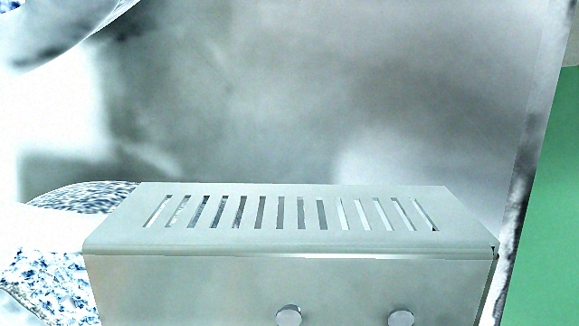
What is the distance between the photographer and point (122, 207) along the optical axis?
0.07 meters

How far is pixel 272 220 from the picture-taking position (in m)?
0.07

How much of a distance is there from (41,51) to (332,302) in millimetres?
121

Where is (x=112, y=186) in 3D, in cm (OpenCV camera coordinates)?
(-9.7, 1.3, 18.0)

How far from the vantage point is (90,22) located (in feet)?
0.37

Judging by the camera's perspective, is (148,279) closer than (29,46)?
Yes

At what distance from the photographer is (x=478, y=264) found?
6.2cm

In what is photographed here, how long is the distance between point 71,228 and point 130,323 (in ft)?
0.30

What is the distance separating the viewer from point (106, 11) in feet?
0.38

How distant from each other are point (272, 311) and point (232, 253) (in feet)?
0.05

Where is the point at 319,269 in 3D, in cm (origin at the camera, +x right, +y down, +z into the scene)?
(0.6, 2.0, 6.3)

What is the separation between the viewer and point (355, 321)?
0.223ft

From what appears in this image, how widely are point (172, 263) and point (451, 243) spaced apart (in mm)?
54

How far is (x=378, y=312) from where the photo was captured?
0.220 ft

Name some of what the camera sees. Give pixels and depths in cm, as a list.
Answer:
- white metal casing (428, 274): 6.3 cm

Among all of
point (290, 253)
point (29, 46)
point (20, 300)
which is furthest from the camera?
point (20, 300)

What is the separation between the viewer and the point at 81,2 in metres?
0.11

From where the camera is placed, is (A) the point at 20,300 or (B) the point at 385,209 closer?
(B) the point at 385,209
